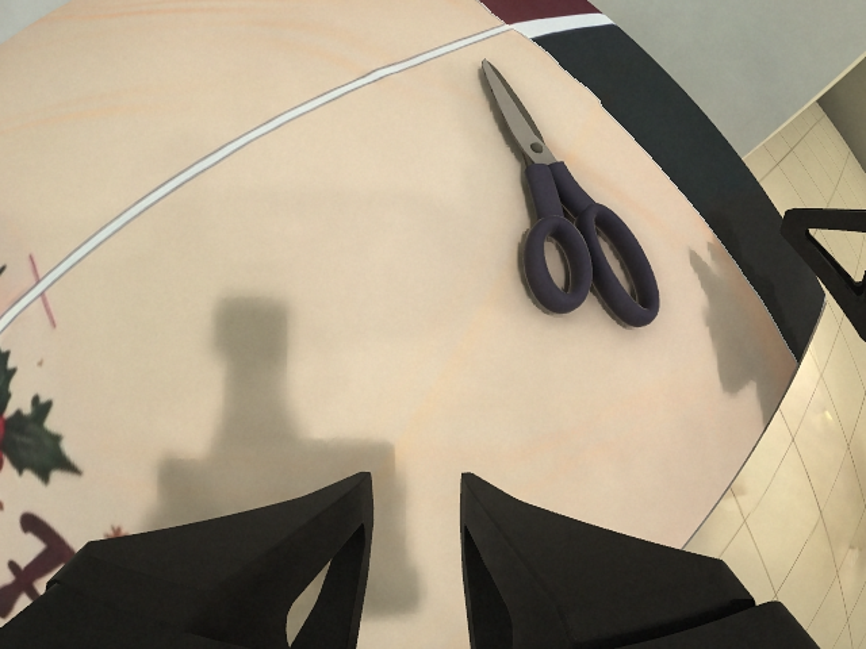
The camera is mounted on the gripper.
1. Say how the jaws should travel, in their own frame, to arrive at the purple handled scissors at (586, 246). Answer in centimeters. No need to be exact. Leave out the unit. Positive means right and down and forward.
(8, -6, 12)
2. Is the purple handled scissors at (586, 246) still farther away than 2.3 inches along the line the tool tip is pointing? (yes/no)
Yes
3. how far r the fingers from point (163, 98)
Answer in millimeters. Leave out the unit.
269
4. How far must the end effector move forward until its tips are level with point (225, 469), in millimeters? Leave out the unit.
51
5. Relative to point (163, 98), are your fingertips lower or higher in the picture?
Lower
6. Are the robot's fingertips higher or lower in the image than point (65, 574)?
Higher
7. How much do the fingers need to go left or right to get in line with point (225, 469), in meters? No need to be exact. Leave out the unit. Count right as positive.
-0.08
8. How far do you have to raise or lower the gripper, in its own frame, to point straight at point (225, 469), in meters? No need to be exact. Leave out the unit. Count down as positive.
0.03
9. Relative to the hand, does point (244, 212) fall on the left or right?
left
